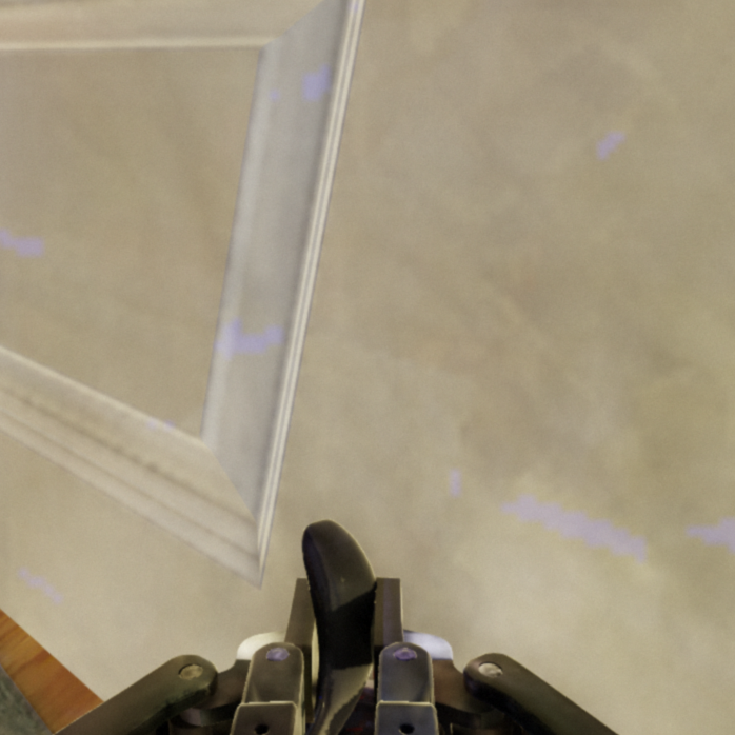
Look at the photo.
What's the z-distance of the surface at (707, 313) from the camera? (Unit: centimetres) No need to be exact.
18
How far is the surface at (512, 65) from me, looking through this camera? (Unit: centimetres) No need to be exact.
21
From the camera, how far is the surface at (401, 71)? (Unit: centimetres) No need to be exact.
24
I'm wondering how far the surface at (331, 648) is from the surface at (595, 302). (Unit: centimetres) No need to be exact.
12
